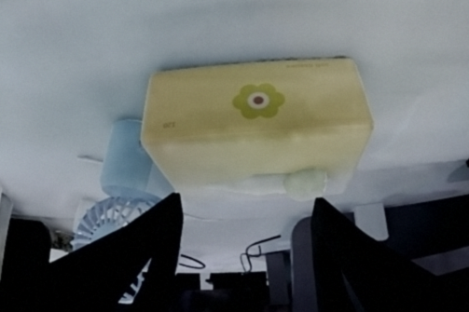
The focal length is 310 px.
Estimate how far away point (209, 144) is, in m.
0.161
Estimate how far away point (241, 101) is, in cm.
16.4
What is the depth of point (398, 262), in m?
0.061
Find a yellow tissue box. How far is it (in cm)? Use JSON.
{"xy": [204, 113], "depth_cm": 16.3}
